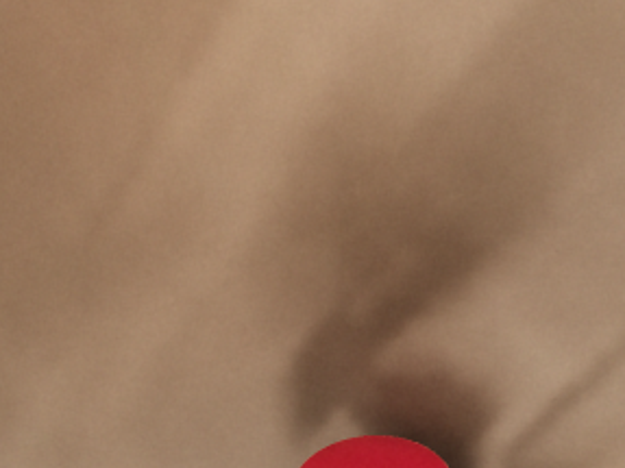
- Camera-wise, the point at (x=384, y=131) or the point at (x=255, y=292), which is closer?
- Of the point at (x=255, y=292) and the point at (x=384, y=131), the one nearer the lens is the point at (x=384, y=131).
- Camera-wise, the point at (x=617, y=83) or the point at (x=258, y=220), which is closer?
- Of the point at (x=258, y=220) and the point at (x=617, y=83), the one nearer the lens is the point at (x=617, y=83).
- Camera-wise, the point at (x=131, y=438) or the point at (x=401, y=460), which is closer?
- Of the point at (x=401, y=460) and the point at (x=131, y=438), the one nearer the lens is the point at (x=401, y=460).
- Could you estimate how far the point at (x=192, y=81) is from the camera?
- The point at (x=192, y=81) is at a depth of 0.164 m.
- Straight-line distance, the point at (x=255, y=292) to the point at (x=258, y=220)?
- The straight-line distance between the point at (x=255, y=292) and the point at (x=258, y=220) is 0.020 m.
